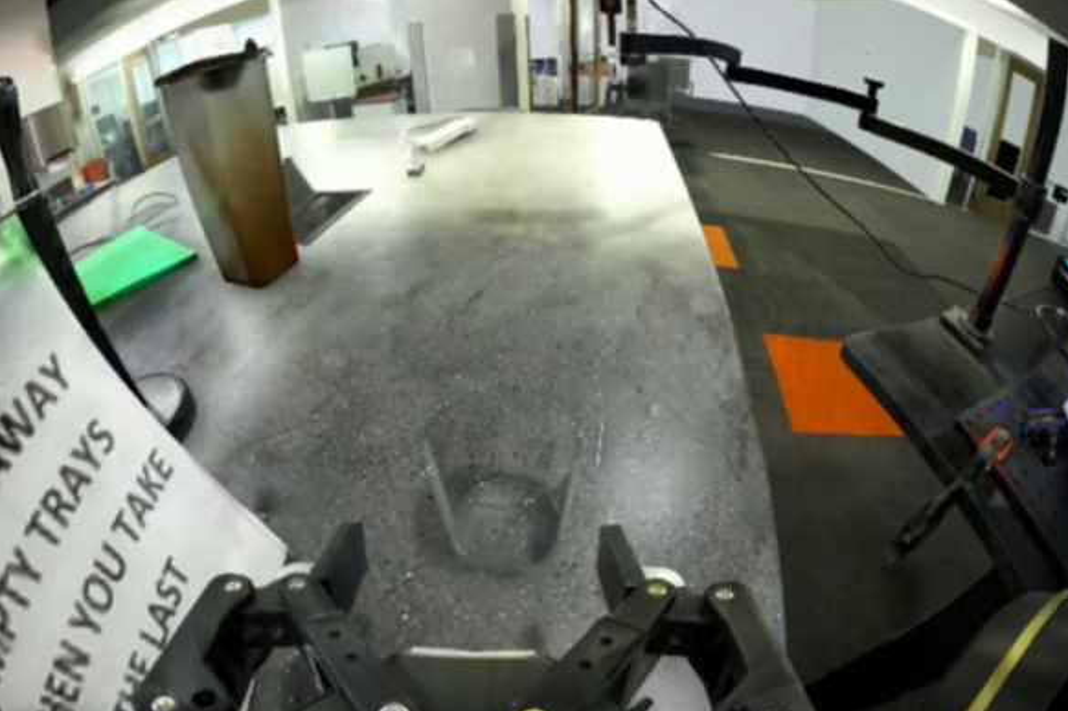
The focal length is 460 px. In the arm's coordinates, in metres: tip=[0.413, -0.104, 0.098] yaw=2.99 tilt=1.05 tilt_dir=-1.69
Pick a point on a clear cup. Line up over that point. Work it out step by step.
Clear cup: pixel (534, 441)
Going straight down, the gripper lands at: (495, 615)
Error right in the image ≈ 0.026 m
Error up in the image ≈ 0.096 m
Image right, in the arm's axes = (cos(yaw), sin(yaw)) = (cos(2.99), sin(2.99)) = (-0.989, 0.151)
Image up, in the arm's axes = (-sin(yaw), cos(yaw)) = (-0.151, -0.989)
Move = error right × image right + error up × image up = 0.026 × (-0.989, 0.151) + 0.096 × (-0.151, -0.989) = (-0.040, -0.091) m
New position = tip + move = (0.413, -0.104) + (-0.040, -0.091) = (0.373, -0.195) m
Distance to move = √((-0.040)² + (-0.091)²) = 0.099 m
Already lined up (within 0.02 m)? 0.099 ≥ 0.02, so no
